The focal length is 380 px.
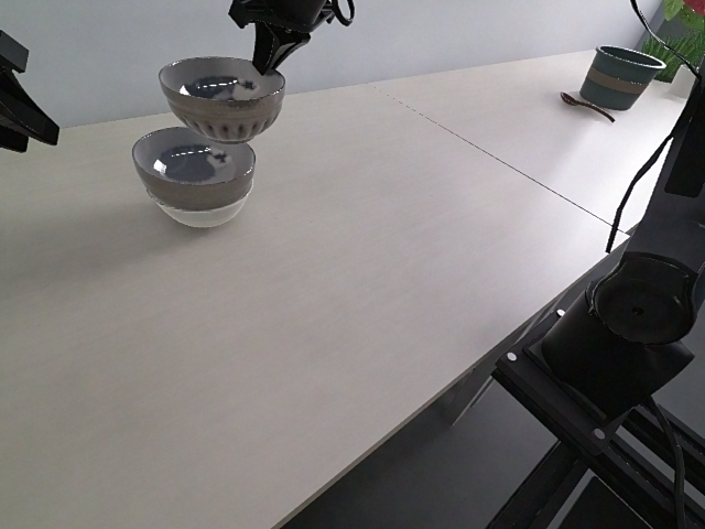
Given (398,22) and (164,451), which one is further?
(398,22)

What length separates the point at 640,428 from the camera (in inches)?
15.26

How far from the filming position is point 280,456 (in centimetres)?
32.5

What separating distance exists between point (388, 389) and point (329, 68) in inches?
31.37

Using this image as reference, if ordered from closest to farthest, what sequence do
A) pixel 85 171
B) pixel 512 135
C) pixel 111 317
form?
1. pixel 111 317
2. pixel 85 171
3. pixel 512 135

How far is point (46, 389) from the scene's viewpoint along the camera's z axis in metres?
0.337

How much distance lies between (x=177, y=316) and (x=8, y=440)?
0.527ft

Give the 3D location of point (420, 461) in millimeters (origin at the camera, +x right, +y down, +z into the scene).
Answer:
(190, 550, 1066)

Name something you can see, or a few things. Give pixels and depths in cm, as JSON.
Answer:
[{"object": "grey bowl", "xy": [212, 83], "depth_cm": 50.3}, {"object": "white bowl", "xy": [214, 215], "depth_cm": 47.2}, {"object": "flower pot", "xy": [615, 79], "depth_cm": 108.9}]

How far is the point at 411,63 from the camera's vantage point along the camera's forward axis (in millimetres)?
1069

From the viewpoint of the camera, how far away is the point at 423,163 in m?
0.734

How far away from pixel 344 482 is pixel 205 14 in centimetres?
109.1

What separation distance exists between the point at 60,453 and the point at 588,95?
4.736 ft

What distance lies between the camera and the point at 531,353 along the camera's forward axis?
38.7cm

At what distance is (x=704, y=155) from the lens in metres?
0.236

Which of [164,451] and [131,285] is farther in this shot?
[131,285]

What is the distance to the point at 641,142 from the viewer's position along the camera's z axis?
0.984 meters

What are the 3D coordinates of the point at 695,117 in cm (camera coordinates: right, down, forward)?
(20.9, -9.0, 23.2)
